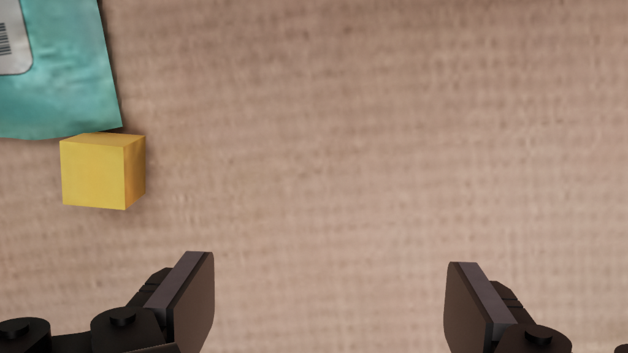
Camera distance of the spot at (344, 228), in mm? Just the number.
330

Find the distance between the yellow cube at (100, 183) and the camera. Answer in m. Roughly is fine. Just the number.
0.29

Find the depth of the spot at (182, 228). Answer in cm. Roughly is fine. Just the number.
33

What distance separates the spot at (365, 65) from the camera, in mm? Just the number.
307

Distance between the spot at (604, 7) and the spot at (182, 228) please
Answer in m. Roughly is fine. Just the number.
0.27

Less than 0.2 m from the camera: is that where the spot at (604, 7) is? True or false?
false

